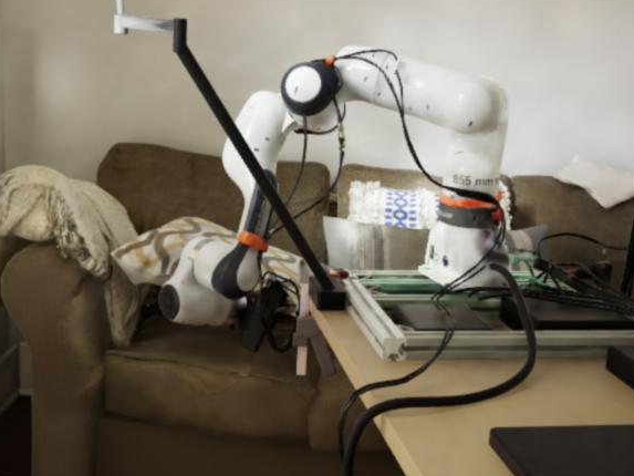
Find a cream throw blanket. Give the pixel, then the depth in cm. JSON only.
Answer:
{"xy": [9, 208], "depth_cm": 200.9}

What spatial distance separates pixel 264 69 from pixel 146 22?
1309 millimetres

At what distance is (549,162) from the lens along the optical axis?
2872 mm

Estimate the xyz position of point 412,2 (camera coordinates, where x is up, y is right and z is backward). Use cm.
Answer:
(73.1, 29.6, -275.9)

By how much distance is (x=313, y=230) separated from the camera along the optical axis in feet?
8.348

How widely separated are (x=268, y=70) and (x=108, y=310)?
103.6cm

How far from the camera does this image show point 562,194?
103.27 inches

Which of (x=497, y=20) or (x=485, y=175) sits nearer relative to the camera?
(x=485, y=175)

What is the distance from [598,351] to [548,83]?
60.50 inches

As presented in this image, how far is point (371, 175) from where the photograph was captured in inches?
103.98

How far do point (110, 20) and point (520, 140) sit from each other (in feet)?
4.442

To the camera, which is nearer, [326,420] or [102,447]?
[326,420]

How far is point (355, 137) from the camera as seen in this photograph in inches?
112.10

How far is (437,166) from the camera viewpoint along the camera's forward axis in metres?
2.871

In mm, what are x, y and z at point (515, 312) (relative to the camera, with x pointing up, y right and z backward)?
(-133, 353, -1576)

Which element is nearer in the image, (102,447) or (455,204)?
(455,204)

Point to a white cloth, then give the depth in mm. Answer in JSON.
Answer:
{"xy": [582, 174], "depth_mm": 2657}

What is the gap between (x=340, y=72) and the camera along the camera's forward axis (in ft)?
5.652

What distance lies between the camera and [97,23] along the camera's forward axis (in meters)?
2.761
